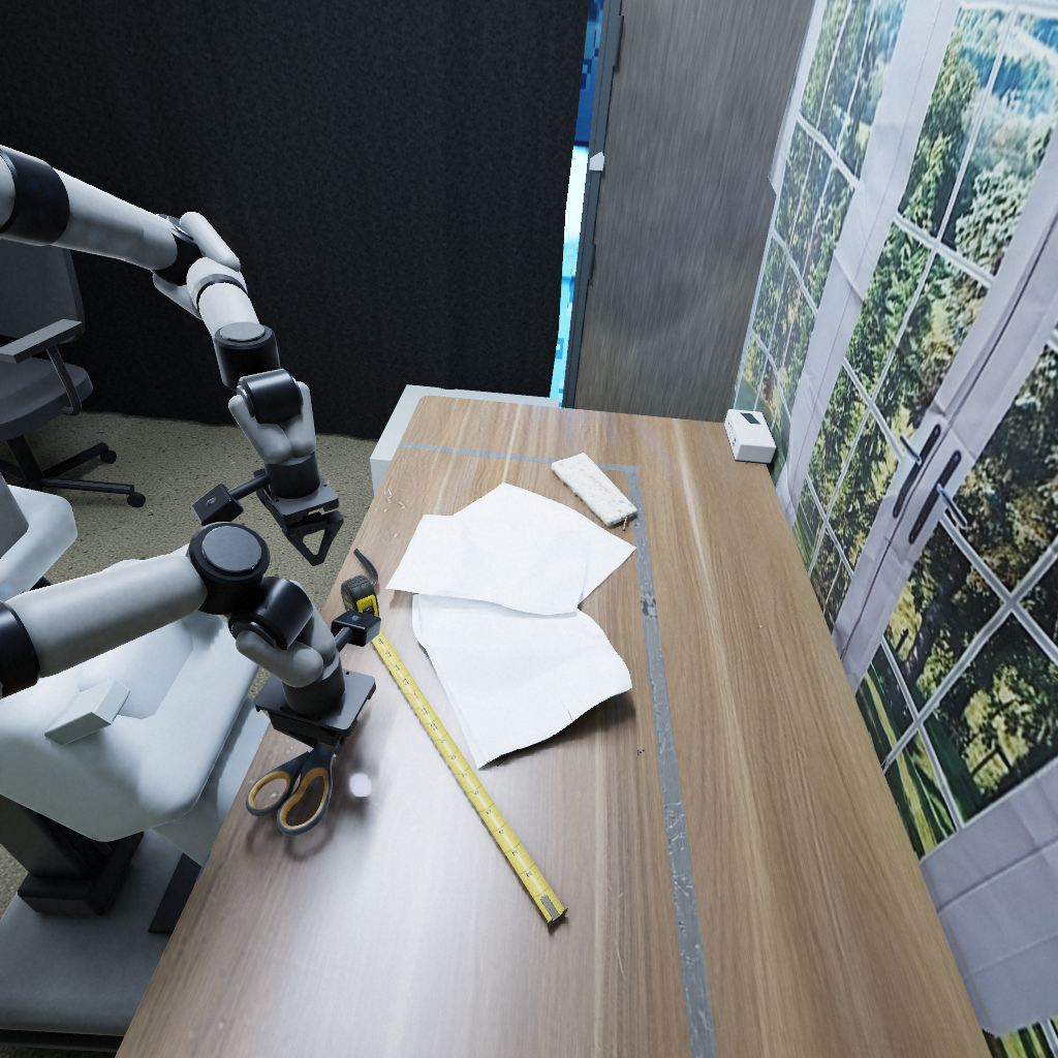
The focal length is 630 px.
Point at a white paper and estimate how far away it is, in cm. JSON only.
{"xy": [468, 561], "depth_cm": 98.0}
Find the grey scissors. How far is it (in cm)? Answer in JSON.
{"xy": [296, 767], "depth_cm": 66.6}
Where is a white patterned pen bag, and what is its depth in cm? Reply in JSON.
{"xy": [586, 474], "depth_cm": 116.8}
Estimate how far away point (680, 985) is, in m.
0.571
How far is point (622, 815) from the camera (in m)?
0.689
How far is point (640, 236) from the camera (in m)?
2.259
